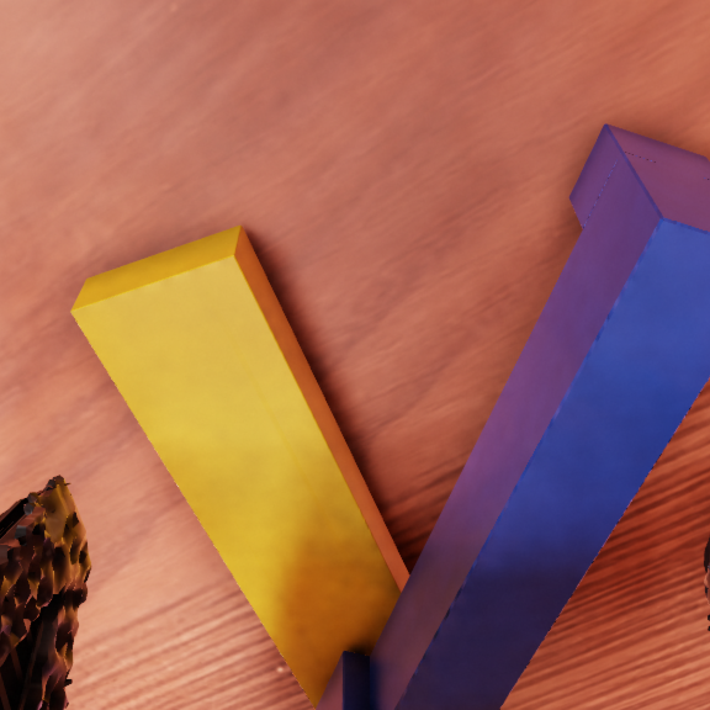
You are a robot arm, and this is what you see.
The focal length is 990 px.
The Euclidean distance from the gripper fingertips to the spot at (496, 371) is 35 millimeters.
